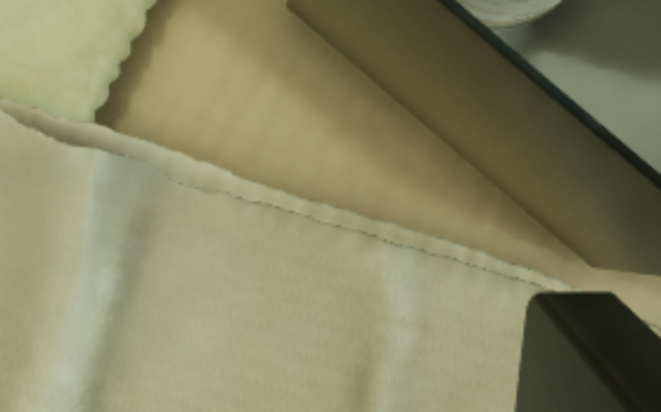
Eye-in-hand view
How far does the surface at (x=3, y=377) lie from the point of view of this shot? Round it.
12 inches
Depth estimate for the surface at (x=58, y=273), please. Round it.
12 inches
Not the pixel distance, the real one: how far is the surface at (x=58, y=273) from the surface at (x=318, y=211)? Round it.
3 inches
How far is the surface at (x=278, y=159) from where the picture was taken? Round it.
13 inches
